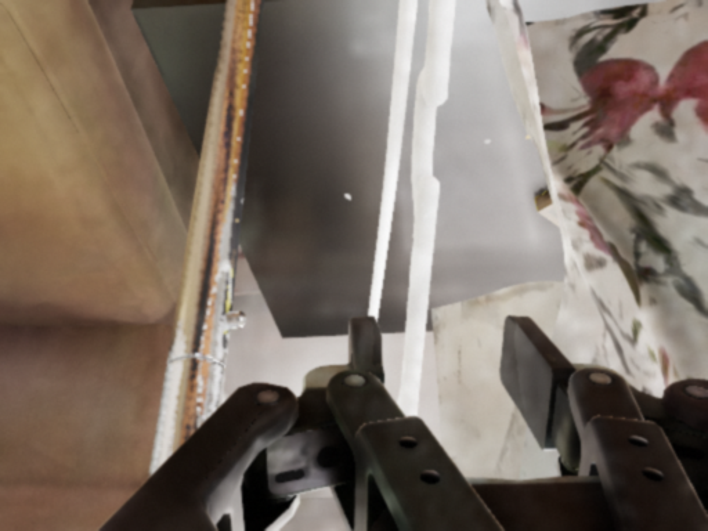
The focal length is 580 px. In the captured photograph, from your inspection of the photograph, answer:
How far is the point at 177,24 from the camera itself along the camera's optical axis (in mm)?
433

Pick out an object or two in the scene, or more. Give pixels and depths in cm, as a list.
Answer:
- clothes rack (235, 68): 33.7 cm
- white clothes hanger (418, 303): 19.2 cm

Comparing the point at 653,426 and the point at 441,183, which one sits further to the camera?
the point at 441,183

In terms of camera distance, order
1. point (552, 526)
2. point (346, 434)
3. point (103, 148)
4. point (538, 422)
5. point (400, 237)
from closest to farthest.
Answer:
point (552, 526) → point (346, 434) → point (538, 422) → point (103, 148) → point (400, 237)

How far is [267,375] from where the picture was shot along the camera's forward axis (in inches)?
50.04

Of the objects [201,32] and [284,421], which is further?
[201,32]

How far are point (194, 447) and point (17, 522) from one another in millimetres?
854

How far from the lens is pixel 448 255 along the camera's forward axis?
707 millimetres

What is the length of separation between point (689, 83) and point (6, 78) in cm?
47.4

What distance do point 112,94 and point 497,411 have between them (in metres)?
0.49

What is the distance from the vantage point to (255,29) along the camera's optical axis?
365 millimetres

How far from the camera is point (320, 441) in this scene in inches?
4.67

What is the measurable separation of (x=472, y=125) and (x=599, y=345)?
0.36 m

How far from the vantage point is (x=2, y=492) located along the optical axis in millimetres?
766

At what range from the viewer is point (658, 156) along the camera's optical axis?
26.2 cm

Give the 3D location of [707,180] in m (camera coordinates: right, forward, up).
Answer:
(0.149, 0.243, 0.036)

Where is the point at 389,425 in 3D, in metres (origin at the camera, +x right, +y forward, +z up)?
(0.006, 0.101, -0.028)

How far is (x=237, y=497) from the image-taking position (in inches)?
3.96
